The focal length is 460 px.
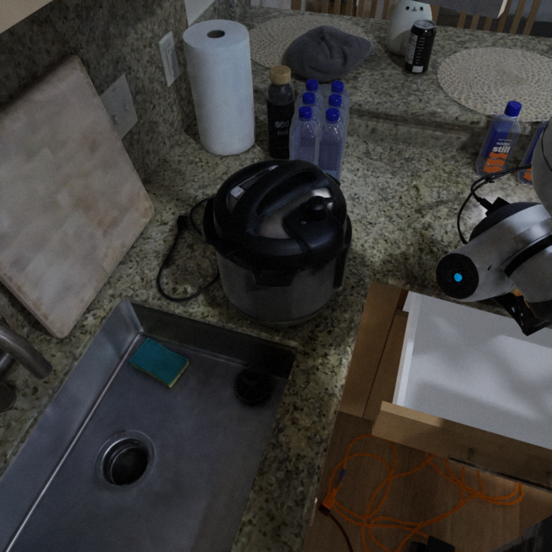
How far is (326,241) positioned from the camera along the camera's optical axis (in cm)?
70.9

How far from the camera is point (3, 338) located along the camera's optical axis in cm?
52.8

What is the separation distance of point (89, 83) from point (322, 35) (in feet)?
2.282

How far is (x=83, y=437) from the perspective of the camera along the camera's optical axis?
3.016 ft

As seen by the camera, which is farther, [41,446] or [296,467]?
[41,446]

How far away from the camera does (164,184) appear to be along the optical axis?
3.845 ft

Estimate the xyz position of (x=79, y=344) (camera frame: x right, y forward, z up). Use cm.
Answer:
(-37.4, 87.8, -13.1)

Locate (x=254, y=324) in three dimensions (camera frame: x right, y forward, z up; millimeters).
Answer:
(-43, 898, -94)

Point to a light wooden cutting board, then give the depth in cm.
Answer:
[46, 198], 80.3 cm

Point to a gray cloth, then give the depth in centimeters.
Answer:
[342,55], 122.3 centimeters

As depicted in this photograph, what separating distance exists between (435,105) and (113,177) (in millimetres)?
801

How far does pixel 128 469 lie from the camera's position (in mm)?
938

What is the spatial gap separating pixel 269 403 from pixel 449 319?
0.450 meters

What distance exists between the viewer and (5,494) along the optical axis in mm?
762

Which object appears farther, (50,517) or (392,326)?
(392,326)

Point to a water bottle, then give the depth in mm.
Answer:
[495,152], 1101 mm

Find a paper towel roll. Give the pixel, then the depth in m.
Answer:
(221, 42), 1.041 m

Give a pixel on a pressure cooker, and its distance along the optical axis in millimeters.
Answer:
[266, 223], 731 millimeters

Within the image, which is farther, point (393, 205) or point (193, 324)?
point (393, 205)

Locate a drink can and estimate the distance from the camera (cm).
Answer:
(423, 46), 119.6 cm

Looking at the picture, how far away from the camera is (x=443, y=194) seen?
1124 mm

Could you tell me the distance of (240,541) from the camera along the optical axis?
2.177 feet

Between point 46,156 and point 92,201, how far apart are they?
13.3cm
